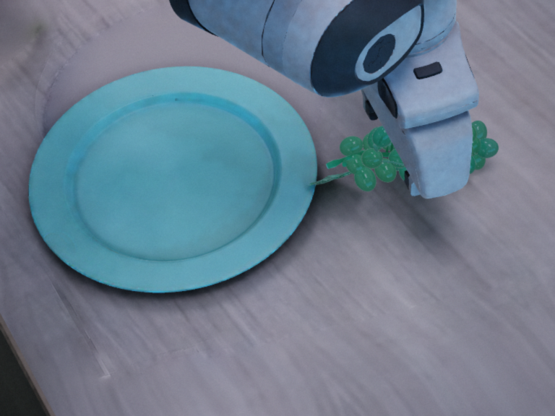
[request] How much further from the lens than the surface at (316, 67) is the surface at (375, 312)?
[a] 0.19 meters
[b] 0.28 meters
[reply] a
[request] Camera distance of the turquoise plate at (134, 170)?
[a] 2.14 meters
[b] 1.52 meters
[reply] b
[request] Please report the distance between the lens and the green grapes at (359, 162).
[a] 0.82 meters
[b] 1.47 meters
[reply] b
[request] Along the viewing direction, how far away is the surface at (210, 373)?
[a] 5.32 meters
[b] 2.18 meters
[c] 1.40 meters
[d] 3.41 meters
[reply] c
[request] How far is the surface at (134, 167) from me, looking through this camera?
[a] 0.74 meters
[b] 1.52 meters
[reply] b
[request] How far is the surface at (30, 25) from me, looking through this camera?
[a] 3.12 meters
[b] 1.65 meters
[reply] b
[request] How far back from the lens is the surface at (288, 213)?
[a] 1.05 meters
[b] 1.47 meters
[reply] b
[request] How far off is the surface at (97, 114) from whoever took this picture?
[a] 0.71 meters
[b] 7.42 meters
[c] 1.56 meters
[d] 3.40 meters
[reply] c
